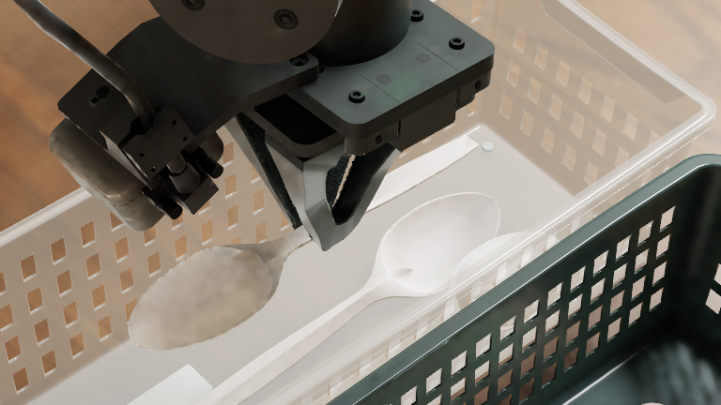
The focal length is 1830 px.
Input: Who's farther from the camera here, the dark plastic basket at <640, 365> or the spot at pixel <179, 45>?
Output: The dark plastic basket at <640, 365>
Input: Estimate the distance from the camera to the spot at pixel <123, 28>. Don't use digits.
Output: Eighty-eight centimetres
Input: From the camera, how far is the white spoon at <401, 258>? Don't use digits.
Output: Seventy-eight centimetres
